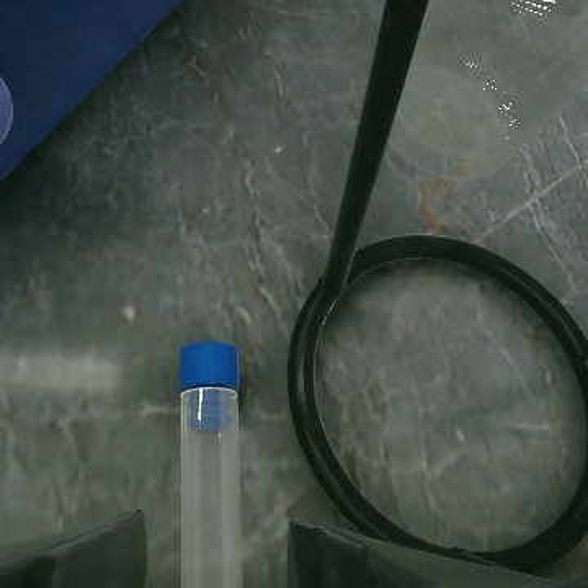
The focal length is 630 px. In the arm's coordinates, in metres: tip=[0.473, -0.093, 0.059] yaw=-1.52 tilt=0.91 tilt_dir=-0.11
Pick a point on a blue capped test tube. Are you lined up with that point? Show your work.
Blue capped test tube: at (222, 541)
Spot straight below the gripper: (192, 509)
Error right in the picture ≈ 0.006 m
Error up in the picture ≈ -0.006 m
Picture right, in the arm's axes = (cos(yaw), sin(yaw)) = (cos(-1.52), sin(-1.52)) = (0.051, -0.999)
Picture up, in the arm's axes = (-sin(yaw), cos(yaw)) = (0.999, 0.051)
Move = error right × picture right + error up × picture up = 0.006 × (0.051, -0.999) + (-0.006) × (0.999, 0.051) = (-0.006, -0.006) m
Target = tip + move = (0.473, -0.093) + (-0.006, -0.006) = (0.467, -0.099) m
Distance to move = √((-0.006)² + (-0.006)²) = 0.008 m
Lined up (within 0.02 m)? 0.008 < 0.02, so yes
